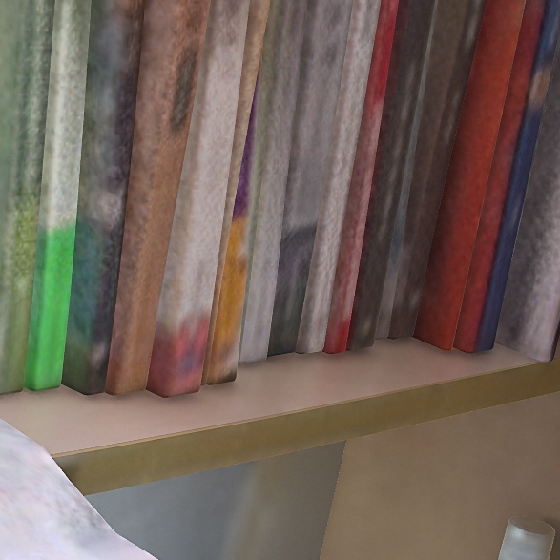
Is the gap between the camera and point (x=352, y=216) smaller than 240 centimetres?
Options: Yes | No
Yes
The book at (x=547, y=241) is how far from the camera?
Options: 29.6 centimetres | 59.0 centimetres | 117.4 centimetres | 233.8 centimetres
117.4 centimetres
how far away is point (x=26, y=455) from the camera in this shot
Options: 86.2 centimetres | 368.6 centimetres | 762.3 centimetres | 178.2 centimetres
86.2 centimetres
